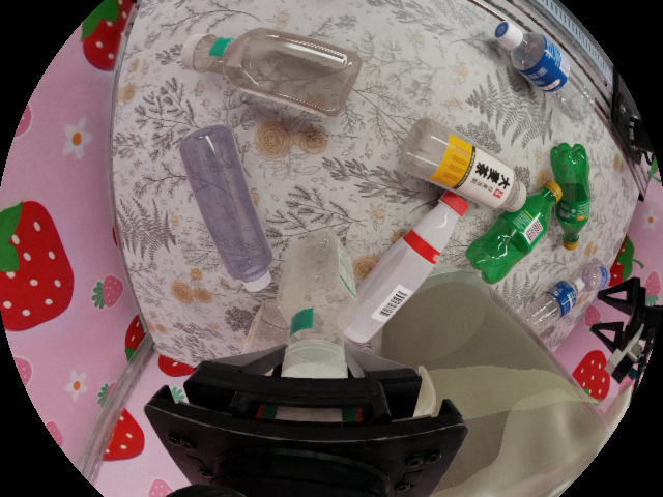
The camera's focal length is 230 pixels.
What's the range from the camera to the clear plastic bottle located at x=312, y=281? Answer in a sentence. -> That's 16.7 centimeters.
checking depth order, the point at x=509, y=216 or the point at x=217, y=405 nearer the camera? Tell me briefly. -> the point at x=217, y=405
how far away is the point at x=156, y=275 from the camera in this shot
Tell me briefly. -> Depth: 29.2 centimeters.
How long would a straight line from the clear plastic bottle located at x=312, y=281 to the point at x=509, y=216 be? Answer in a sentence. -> They're about 23.5 centimeters apart.
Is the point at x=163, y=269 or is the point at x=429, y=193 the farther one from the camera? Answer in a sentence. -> It's the point at x=163, y=269.
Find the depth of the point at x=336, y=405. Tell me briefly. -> Close to 5.7 centimeters.
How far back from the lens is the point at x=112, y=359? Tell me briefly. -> Depth: 28.5 centimeters.
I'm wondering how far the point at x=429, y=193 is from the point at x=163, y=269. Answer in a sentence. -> The distance is about 37.8 centimeters.
